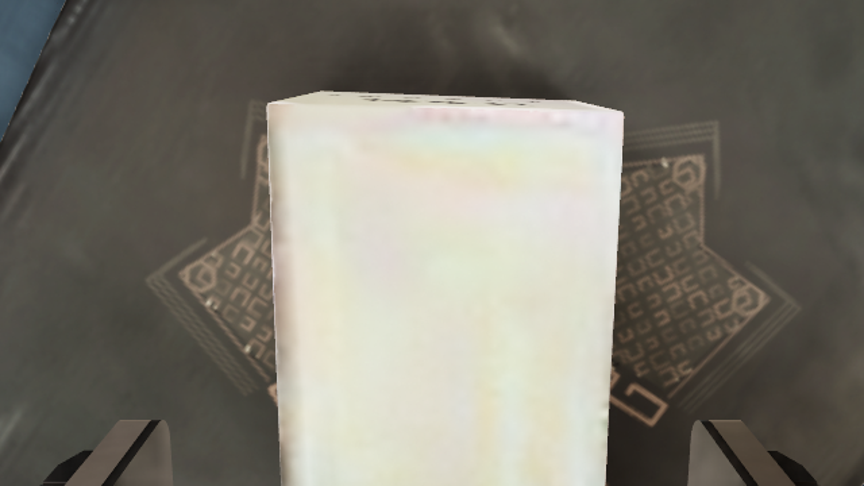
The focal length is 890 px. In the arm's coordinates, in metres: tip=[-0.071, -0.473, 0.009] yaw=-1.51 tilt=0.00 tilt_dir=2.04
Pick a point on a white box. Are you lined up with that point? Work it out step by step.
White box: at (494, 305)
Where the gripper would land: (430, 443)
Offset right in the picture ~ 0.012 m
Offset up in the picture ~ 0.025 m
Picture right, in the arm's axes = (cos(yaw), sin(yaw)) = (cos(-1.51), sin(-1.51)) = (0.061, -0.998)
Picture up, in the arm's axes = (-sin(yaw), cos(yaw)) = (0.998, 0.061)
Move = offset right * picture right + offset up * picture up = 0.012 * (0.061, -0.998) + 0.025 * (0.998, 0.061) = (0.026, -0.010) m
New position = tip + move = (-0.071, -0.473) + (0.026, -0.010) = (-0.045, -0.483) m
Distance to move = sqrt(0.026**2 + (-0.010)**2) = 0.028 m
Lined up (within 0.02 m)? 0.028 >= 0.02, so no
